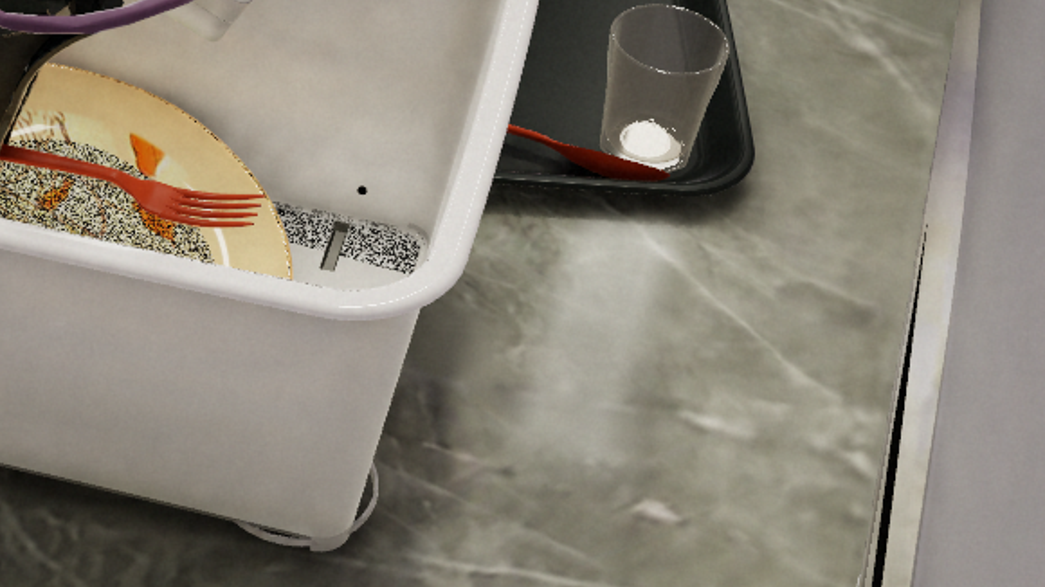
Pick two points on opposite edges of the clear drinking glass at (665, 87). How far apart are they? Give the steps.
Actual size ≈ 5.0 cm
Endpoints: (607, 69), (709, 101)
Size in the image = √((709 − 607)² + (101 − 69)²) = 107 px
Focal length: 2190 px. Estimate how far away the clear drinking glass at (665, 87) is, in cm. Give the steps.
Distance = focal length × actual size ÷ size in the image = 2190 × 5.0 ÷ 107 = 102.3 cm
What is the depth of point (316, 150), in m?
0.988
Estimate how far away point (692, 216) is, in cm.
103.6
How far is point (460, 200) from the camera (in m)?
0.760
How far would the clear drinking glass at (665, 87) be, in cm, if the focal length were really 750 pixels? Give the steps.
Distance = focal length × actual size ÷ size in the image = 750 × 5.0 ÷ 107 = 35.0 cm
